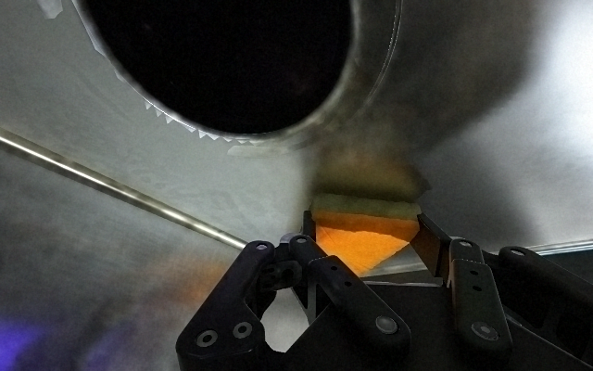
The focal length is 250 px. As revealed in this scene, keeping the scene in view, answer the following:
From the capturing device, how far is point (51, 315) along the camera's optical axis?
113mm

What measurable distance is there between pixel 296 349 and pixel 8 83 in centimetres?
14.3

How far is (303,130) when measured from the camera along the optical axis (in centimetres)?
11.7

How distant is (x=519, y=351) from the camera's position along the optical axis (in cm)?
6.6

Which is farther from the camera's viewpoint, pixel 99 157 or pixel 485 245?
pixel 485 245

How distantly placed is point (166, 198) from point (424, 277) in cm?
24.2

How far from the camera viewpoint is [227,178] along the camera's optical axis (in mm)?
148

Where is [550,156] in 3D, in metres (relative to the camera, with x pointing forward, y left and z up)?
(0.122, -0.125, 0.014)

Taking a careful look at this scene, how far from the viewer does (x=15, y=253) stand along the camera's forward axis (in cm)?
10.9

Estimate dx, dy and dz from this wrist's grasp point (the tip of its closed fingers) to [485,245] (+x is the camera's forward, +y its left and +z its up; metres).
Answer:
(0.041, -0.117, -0.026)

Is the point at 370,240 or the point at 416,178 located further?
the point at 370,240

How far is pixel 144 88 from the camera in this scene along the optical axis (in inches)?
4.11

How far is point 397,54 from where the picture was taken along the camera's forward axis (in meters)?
0.086

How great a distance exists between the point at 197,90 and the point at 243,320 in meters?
0.100

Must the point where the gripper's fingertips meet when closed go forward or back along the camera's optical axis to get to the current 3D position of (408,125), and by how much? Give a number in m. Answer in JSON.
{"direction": "back", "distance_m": 0.057}

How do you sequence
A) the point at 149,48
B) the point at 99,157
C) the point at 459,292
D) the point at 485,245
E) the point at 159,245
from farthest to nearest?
the point at 485,245 → the point at 159,245 → the point at 99,157 → the point at 149,48 → the point at 459,292

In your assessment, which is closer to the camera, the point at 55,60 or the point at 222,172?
the point at 55,60

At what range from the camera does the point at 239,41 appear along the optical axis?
108 millimetres

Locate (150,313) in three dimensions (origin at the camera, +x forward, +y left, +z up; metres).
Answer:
(0.146, 0.086, -0.075)

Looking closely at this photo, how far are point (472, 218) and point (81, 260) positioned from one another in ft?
0.784

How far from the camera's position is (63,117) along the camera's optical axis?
0.109 metres

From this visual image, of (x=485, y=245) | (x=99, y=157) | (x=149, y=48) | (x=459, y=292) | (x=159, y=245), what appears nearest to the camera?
(x=459, y=292)

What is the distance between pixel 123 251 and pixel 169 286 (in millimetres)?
36

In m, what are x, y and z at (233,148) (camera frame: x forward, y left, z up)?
(0.129, 0.033, 0.019)

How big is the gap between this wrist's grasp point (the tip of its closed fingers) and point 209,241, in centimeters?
11.6

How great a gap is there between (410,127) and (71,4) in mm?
130

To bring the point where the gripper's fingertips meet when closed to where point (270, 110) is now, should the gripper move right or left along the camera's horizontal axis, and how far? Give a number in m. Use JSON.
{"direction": "left", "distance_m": 0.056}
